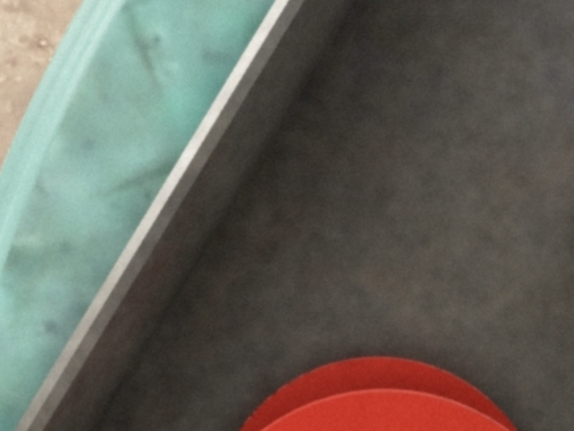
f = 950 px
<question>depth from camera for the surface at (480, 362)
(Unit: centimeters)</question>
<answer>About 13.1 centimetres</answer>
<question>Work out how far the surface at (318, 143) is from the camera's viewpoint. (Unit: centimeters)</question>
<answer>About 13.2 centimetres</answer>
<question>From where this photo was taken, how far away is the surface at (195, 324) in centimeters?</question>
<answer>About 13.3 centimetres</answer>
